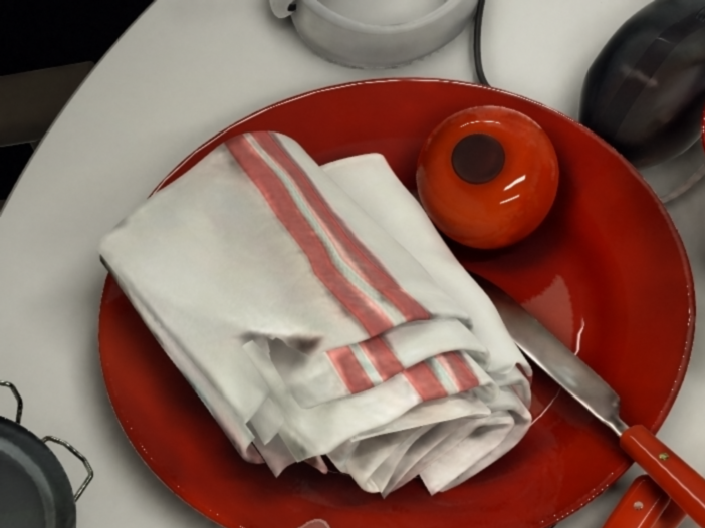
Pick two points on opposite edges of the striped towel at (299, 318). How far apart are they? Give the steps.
Physical size ≈ 10.5 cm
Endpoints: (197, 394), (401, 245)
Apparent size = sqrt((401 - 197)^2 + (394 - 245)^2) = 253 px
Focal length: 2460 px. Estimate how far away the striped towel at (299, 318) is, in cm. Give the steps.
Distance = focal length * physical size / apparent size = 2460 * 10.5 / 253 = 102.1 cm
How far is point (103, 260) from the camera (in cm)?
104.3
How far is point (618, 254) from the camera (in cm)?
108.7
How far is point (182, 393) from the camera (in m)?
1.05
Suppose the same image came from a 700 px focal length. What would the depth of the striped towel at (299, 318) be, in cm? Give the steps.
Distance = focal length * physical size / apparent size = 700 * 10.5 / 253 = 29.1 cm
